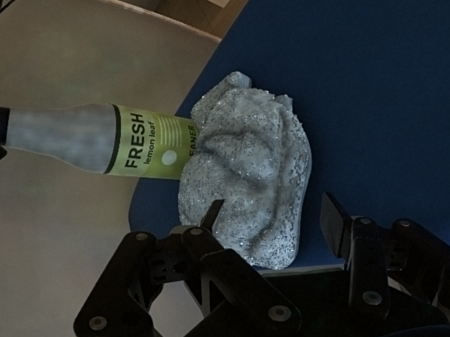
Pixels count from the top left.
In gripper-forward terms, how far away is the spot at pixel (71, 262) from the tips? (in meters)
roughly 0.155 meters
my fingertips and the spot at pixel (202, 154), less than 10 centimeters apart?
yep
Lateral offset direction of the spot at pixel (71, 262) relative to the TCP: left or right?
left
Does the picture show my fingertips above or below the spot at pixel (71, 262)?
above
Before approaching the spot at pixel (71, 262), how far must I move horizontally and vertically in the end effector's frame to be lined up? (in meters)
left: 0.229 meters, down: 0.162 meters
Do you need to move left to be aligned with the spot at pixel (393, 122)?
nope
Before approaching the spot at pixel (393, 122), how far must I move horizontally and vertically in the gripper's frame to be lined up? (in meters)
right: 0.082 meters, up: 0.050 meters
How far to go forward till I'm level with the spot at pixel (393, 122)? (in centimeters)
roughly 1.0 centimeters
